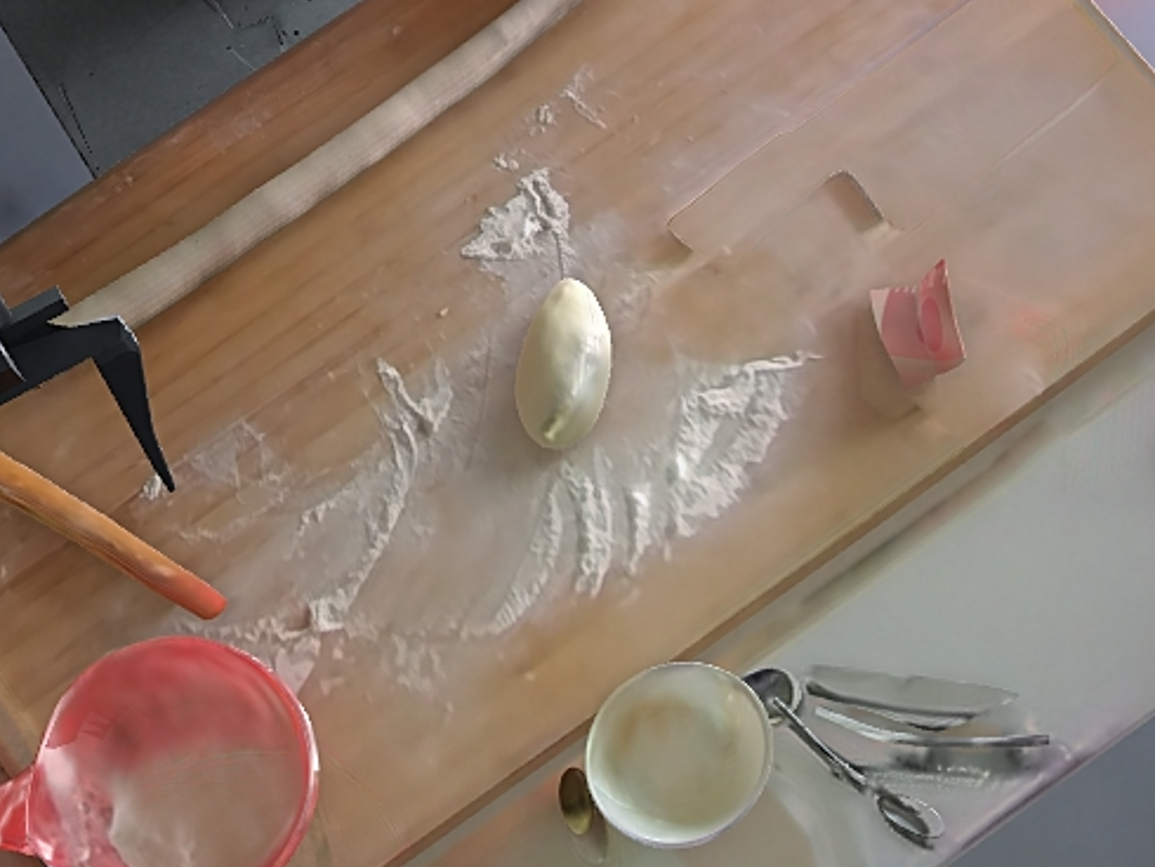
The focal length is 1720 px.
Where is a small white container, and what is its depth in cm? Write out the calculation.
Pixel: (663, 722)
Edge pixels: (585, 755), (773, 755)
Span in pixels = 773 - 585 = 188 px
Physical span: about 11.1 cm
Depth = focal length * physical span / span in pixels = 1720 * 11.1 / 188 = 101.6 cm
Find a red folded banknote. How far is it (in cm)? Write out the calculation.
Pixel: (901, 331)
Edge pixels: (907, 287), (944, 372)
Span in pixels = sqrt((944 - 907)^2 + (372 - 287)^2) = 93 px
Physical span: about 6.1 cm
Depth = focal length * physical span / span in pixels = 1720 * 6.1 / 93 = 112.8 cm
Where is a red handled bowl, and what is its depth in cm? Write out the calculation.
Pixel: (173, 811)
Edge pixels: (49, 716), (296, 847)
Span in pixels = sqrt((296 - 49)^2 + (847 - 716)^2) = 280 px
Physical span: about 16.7 cm
Depth = focal length * physical span / span in pixels = 1720 * 16.7 / 280 = 102.6 cm
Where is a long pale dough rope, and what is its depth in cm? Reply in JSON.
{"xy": [458, 71], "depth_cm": 112.3}
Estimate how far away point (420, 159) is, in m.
1.131
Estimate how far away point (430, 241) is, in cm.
111.7
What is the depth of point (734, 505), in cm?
106.5
